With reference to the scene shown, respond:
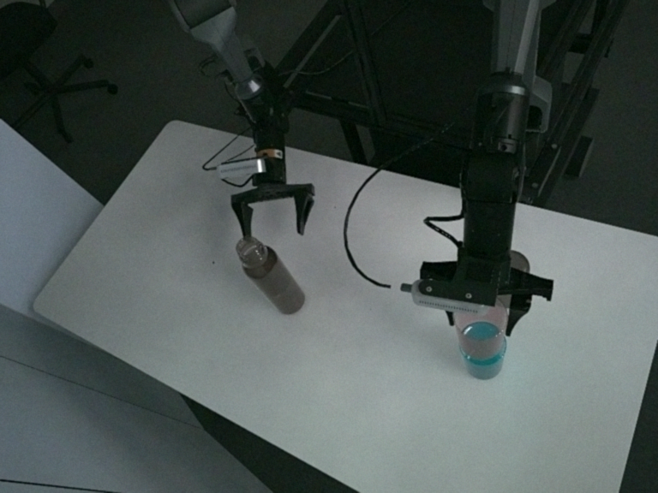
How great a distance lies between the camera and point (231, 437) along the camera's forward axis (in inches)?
66.63

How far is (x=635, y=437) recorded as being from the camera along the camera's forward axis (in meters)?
1.396

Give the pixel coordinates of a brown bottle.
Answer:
(250, 248)

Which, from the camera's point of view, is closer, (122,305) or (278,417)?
(278,417)

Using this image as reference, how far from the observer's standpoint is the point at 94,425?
1.007m

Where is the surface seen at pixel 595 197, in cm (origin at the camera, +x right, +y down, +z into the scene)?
(92.3, -17.1, 177.6)

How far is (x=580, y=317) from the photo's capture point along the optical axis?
860 mm

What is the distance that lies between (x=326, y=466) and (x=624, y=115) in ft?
5.741

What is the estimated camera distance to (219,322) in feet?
3.418

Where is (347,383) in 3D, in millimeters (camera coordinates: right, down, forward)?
(33, 243, 910)

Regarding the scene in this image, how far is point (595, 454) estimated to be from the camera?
0.758 m

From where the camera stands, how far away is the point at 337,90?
48.56 inches

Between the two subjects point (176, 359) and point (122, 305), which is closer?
point (176, 359)

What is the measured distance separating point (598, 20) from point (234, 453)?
1.706 metres

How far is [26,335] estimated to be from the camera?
3.820 feet

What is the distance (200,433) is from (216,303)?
74.7 centimetres

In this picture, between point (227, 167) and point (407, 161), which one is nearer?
point (227, 167)

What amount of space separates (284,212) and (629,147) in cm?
139.6
